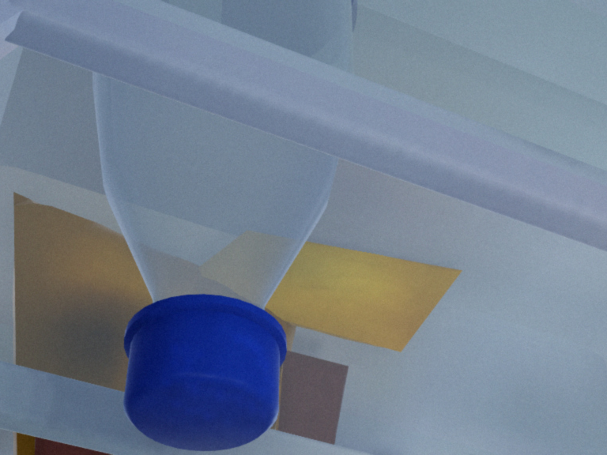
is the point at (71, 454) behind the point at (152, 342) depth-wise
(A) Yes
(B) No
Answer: A
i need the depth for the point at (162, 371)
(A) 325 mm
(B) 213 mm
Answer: B
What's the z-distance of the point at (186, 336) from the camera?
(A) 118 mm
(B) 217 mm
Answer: B
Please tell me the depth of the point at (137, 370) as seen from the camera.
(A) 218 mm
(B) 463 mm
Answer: A
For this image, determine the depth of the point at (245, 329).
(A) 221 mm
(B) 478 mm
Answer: A
